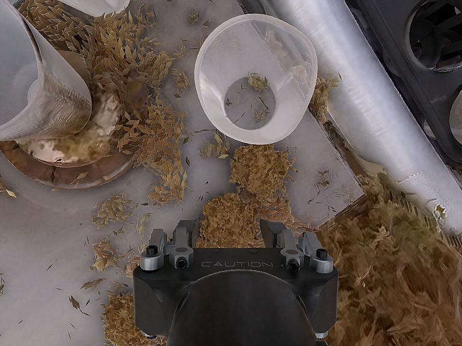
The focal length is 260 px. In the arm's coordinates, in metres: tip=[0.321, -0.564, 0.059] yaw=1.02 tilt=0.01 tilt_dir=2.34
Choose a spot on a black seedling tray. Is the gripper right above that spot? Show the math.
Black seedling tray: pixel (391, 24)
Going straight down, the gripper lands at: (229, 218)
Offset right in the picture ≈ 0.149 m
Offset up in the picture ≈ 0.188 m
Picture right, in the arm's axes = (cos(yaw), sin(yaw)) = (cos(1.02), sin(1.02)) = (0.523, 0.852)
Picture up, in the arm's axes = (-sin(yaw), cos(yaw)) = (-0.852, 0.523)
Move = offset right × picture right + offset up × picture up = 0.149 × (0.523, 0.852) + 0.188 × (-0.852, 0.523) = (-0.082, 0.225) m
New position = tip + move = (0.321, -0.564) + (-0.082, 0.225) = (0.239, -0.339) m
Distance to move = √((-0.082)² + 0.225²) = 0.239 m
Lined up (within 0.02 m)? 0.239 ≥ 0.02, so no
